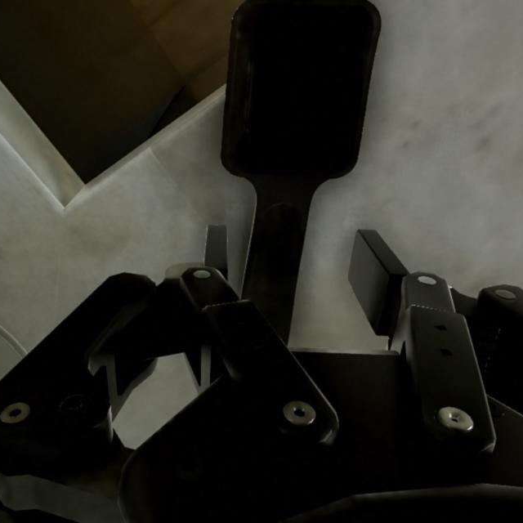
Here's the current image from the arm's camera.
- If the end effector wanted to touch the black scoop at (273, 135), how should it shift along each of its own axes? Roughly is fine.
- left by 1cm, up by 4cm, forward by 1cm
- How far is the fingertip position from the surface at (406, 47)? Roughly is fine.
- approx. 8cm
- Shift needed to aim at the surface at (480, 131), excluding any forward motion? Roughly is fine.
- right by 7cm, up by 4cm
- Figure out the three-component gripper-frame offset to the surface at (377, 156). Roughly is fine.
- right by 3cm, up by 3cm, forward by 2cm
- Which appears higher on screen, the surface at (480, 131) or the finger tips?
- the surface at (480, 131)
